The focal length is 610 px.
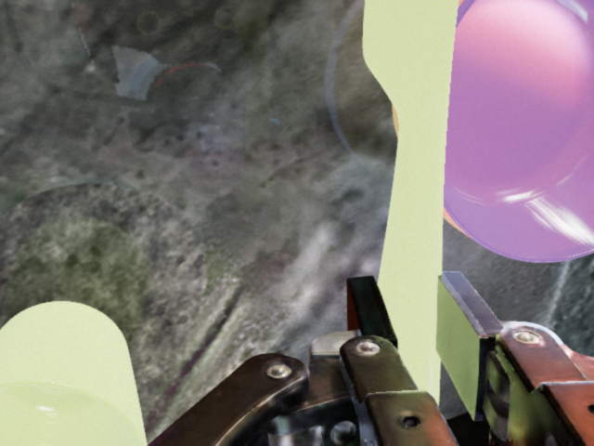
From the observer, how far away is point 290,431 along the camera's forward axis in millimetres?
113

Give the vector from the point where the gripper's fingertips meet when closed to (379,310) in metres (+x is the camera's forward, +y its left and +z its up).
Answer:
(-0.025, 0.009, 0.003)

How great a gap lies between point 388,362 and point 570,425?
0.114 feet

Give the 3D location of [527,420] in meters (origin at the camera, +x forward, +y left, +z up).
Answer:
(0.106, -0.040, -0.034)

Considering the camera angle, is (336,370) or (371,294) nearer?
(336,370)

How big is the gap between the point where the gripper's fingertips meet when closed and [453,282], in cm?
1.8

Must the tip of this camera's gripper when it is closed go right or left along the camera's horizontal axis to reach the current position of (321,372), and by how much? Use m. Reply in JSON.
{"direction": "left", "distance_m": 0.024}

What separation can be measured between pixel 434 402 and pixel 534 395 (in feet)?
0.06

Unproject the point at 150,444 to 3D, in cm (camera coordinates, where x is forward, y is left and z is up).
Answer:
(9.6, 2.3, -3.5)

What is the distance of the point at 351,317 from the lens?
15.7 cm

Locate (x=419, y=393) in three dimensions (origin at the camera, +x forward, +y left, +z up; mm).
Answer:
(99, -20, -27)

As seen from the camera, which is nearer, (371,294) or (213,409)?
(213,409)

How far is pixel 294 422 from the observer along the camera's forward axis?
0.370 feet

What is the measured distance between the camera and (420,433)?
0.292ft

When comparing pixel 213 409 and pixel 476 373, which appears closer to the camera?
pixel 213 409

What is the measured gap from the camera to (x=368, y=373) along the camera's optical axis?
0.368 feet

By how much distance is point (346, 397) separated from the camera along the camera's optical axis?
11.6cm

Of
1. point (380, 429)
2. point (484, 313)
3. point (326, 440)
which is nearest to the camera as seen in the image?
point (380, 429)

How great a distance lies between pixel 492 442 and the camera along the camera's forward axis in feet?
0.42

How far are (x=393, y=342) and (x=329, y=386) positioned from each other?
1.8 cm

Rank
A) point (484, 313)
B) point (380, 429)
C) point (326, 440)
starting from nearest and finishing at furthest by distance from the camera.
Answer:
point (380, 429) < point (326, 440) < point (484, 313)

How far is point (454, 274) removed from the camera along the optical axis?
0.16 m

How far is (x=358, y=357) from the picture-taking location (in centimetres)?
11.8
